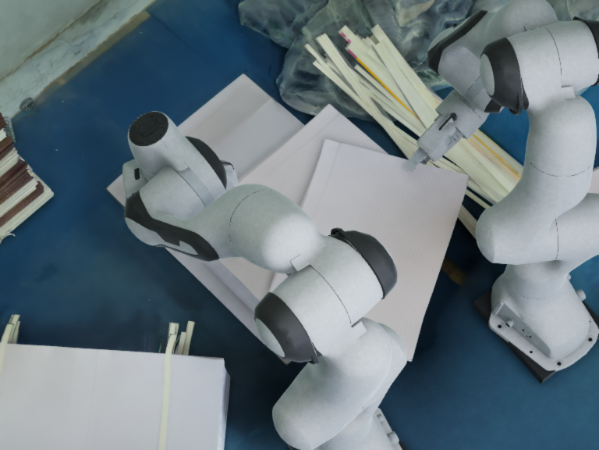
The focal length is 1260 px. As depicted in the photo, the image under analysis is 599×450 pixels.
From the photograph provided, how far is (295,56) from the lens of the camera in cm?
265.9

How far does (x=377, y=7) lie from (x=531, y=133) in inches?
31.40

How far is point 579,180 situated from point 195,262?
87.3cm

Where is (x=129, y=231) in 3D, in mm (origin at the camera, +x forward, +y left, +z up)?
(2595, 351, -14)

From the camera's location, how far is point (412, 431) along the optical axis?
239.2 centimetres

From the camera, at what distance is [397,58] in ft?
8.723

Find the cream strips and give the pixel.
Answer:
(352, 69)

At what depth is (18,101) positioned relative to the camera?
2698 mm

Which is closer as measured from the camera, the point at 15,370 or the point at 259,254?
the point at 259,254

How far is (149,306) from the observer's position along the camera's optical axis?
2.522 m

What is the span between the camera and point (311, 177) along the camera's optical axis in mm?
2497

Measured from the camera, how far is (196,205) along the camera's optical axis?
2.029 m

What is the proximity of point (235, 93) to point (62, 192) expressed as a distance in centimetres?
42.9

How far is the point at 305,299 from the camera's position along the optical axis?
67.95 inches

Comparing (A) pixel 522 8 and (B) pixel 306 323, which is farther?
(A) pixel 522 8

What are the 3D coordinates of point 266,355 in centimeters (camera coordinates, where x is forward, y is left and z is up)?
(246.8, 6.5, -25.7)

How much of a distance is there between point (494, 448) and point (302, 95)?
0.846m
